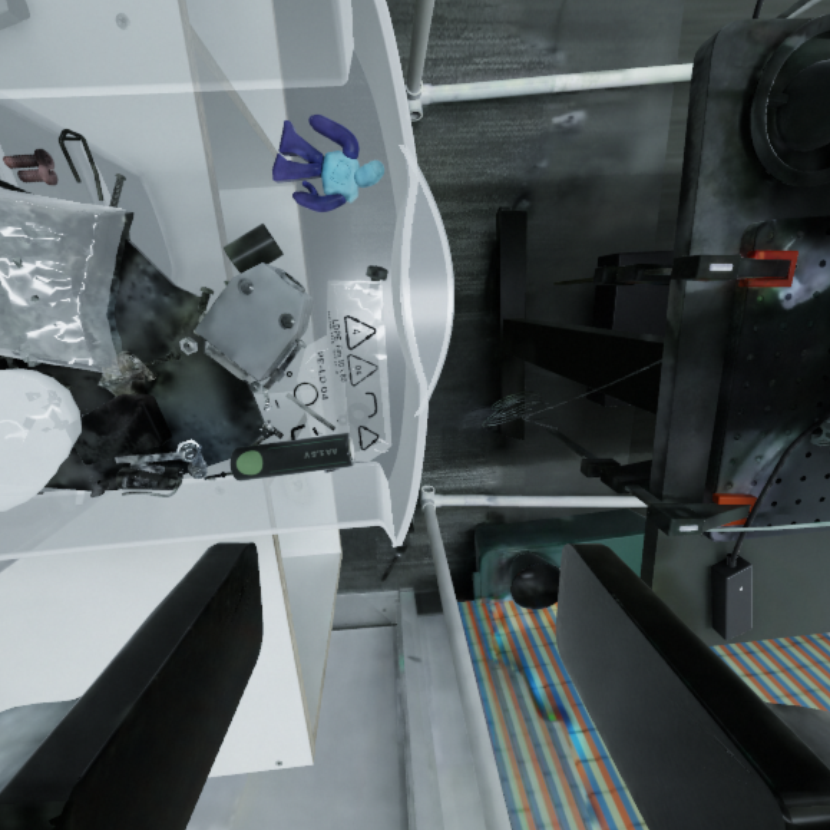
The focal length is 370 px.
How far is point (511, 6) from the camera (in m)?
0.87
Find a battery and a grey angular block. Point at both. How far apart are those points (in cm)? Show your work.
Battery: at (320, 455), depth: about 14.7 cm
Grey angular block: at (264, 306), depth: about 12.8 cm
Gap in the image plane: about 5.7 cm
Depth gap = 14.7 - 12.8 = 1.9 cm
Distance = sqrt(gap in the image plane^2 + depth gap^2) = sqrt(5.7^2 + 1.9^2) = 6.0 cm
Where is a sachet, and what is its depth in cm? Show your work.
Pixel: (341, 383)
Opposite edges: (337, 281), (345, 432)
Size in pixels = sqrt((345 - 337)^2 + (432 - 281)^2) = 151 px
Physical size: about 6.1 cm
Distance from the camera = focal length * physical size / size in pixels = 370 * 6.1 / 151 = 14.9 cm
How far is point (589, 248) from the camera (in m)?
1.02
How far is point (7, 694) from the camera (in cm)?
32.4
